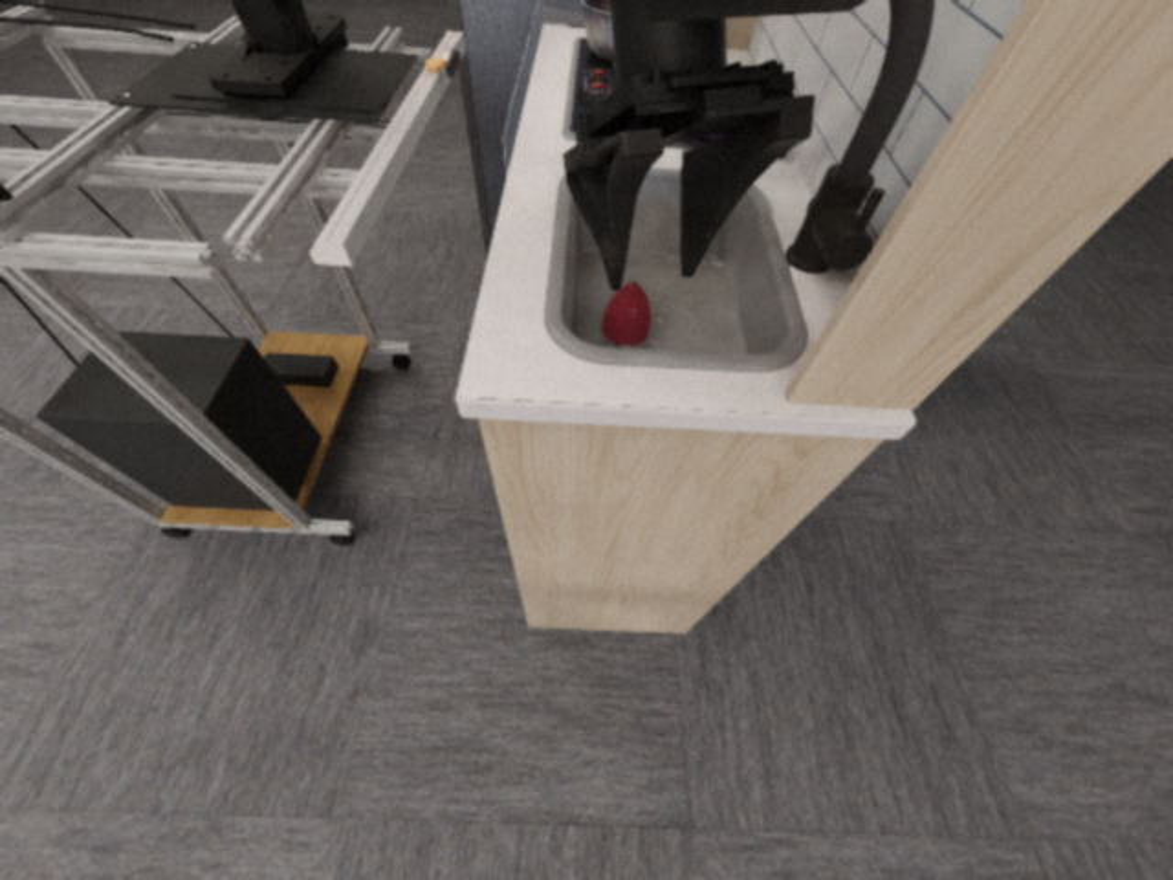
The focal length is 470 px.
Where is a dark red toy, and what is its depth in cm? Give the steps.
Location: (624, 314)
Edge pixels: (625, 286), (625, 346)
Size in pixels = 346 - 286 = 60 px
True size ≈ 4.8 cm
Distance from the camera = focal length · true size / size in pixels = 470 · 4.8 / 60 = 37.6 cm
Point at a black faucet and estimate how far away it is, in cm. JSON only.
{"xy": [855, 242], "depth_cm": 31.0}
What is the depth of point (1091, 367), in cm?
124.5
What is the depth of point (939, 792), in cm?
71.2
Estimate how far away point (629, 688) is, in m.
0.77
